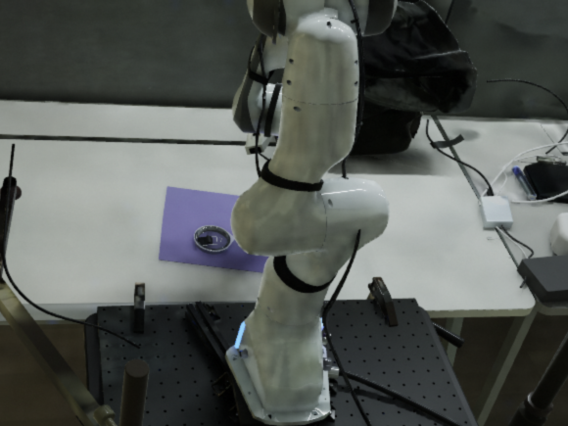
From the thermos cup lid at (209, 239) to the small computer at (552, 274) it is 2.6 ft.
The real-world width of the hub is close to 0.3 ft.
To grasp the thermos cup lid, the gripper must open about 0.3 ft.
